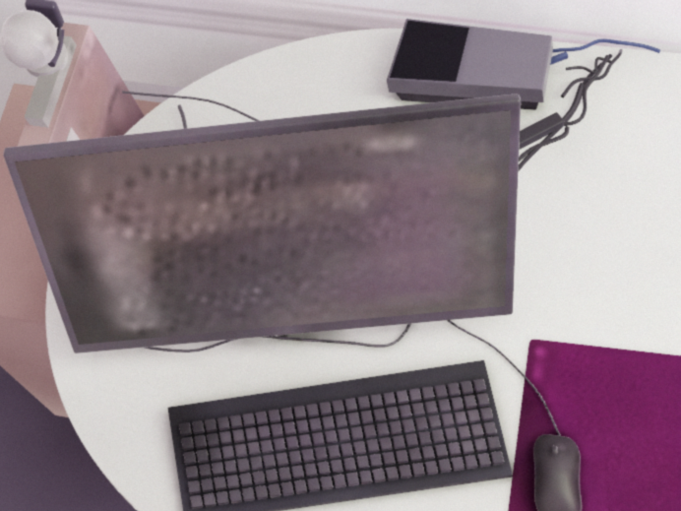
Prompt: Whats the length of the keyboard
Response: I'd put the keyboard at 0.47m.

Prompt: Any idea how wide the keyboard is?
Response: It's about 0.18m across.

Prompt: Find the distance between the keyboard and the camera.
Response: About 1.74m from the camera.

